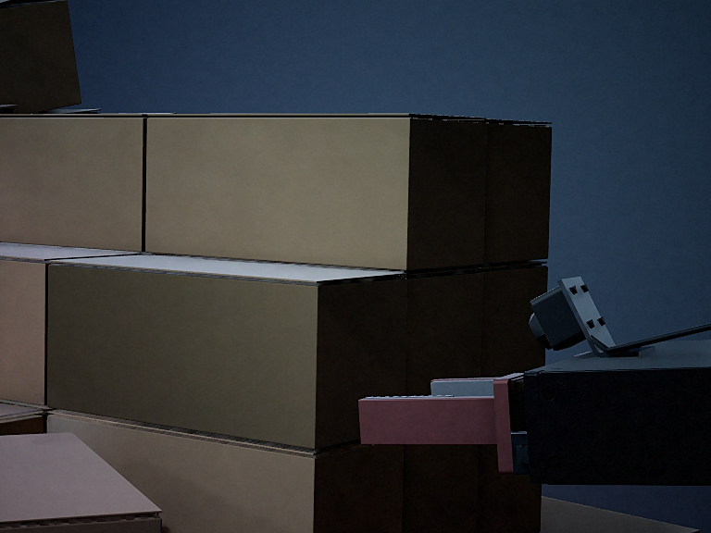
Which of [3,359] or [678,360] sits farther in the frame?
[3,359]

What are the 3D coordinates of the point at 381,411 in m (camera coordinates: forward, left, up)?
(0.659, -0.011, -0.061)

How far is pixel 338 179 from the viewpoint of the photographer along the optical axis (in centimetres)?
97.3

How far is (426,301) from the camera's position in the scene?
966 millimetres

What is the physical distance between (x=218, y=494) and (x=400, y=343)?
0.461ft

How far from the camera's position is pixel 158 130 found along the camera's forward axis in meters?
1.061

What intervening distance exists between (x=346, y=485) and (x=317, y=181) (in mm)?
198

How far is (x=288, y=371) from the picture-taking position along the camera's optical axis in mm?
885

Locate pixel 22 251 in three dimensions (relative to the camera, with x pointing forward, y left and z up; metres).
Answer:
(1.071, 0.228, 0.010)

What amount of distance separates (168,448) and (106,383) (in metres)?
0.063

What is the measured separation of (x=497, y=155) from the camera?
3.381ft

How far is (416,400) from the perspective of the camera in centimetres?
65.1

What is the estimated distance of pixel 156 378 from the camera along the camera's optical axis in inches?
37.22

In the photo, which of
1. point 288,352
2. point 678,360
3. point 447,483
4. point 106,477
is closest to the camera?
point 678,360

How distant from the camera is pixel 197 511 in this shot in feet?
3.053

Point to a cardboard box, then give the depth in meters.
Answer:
(230, 191), 1.026 meters

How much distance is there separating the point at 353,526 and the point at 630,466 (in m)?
0.349

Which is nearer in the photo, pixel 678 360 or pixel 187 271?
pixel 678 360
